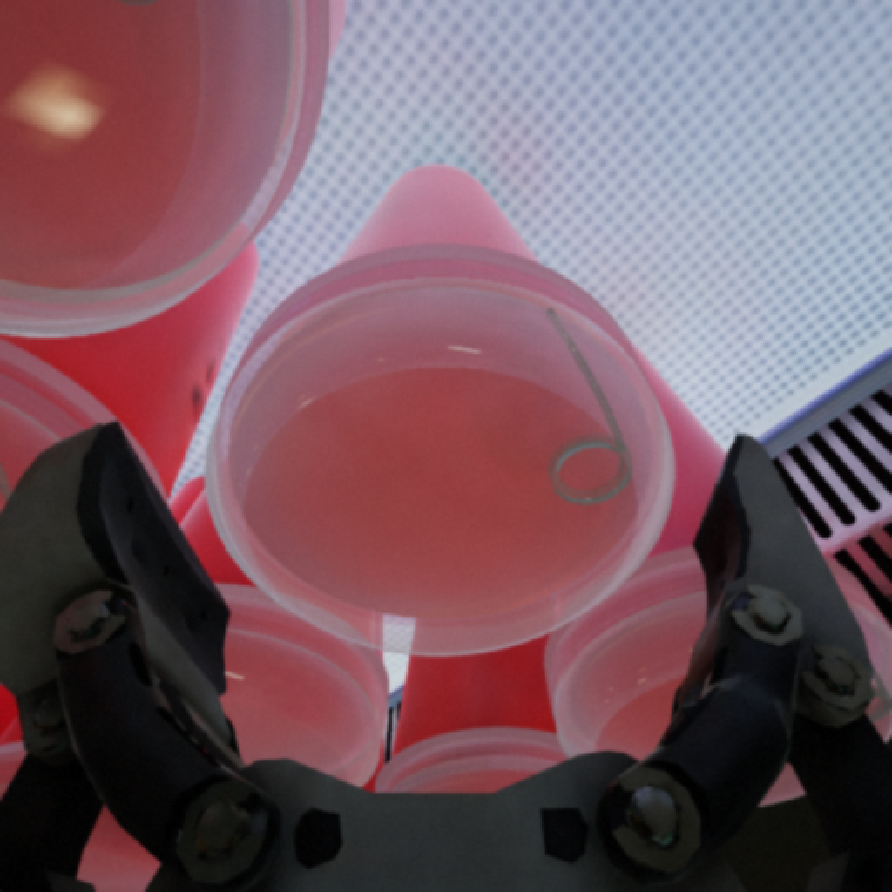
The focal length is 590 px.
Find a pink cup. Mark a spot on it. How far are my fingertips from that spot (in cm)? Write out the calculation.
Where the fingertips would meet: pixel (442, 423), depth ≈ 13.2 cm
Pink cup: pixel (516, 506), depth ≈ 10.5 cm
Ahead = object depth - fingertip depth = 10.5 - 13.2 = -2.7 cm
Right of the fingertips ≈ 1.3 cm
Down from the fingertips ≈ 1.6 cm
Straight-line distance = sqrt(ahead^2 + right^2 + down^2) = sqrt((-2.7)^2 + 1.3^2 + 1.6^2) = 3.4 cm
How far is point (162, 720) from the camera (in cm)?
6.7
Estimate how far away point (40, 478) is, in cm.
8.7
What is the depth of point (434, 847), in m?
0.06
